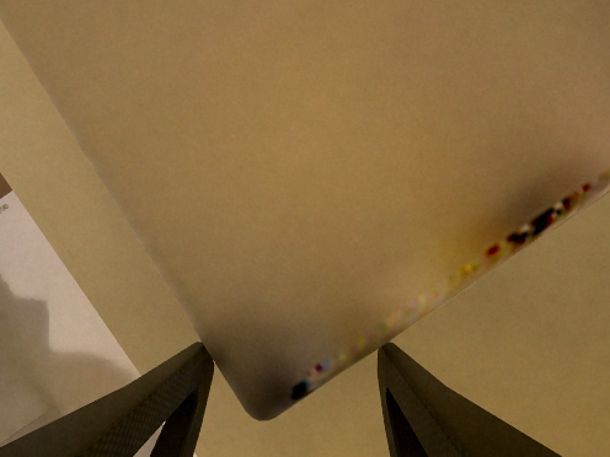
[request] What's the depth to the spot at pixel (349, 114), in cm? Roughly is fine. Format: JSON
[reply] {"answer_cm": 10}
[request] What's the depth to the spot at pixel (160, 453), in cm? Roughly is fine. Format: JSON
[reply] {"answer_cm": 9}
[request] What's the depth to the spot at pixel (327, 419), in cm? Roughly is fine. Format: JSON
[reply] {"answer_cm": 19}
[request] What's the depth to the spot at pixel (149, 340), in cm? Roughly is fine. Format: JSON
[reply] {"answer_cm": 20}
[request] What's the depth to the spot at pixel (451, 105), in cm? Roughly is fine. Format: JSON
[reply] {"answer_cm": 10}
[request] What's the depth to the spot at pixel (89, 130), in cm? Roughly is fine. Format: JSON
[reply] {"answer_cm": 10}
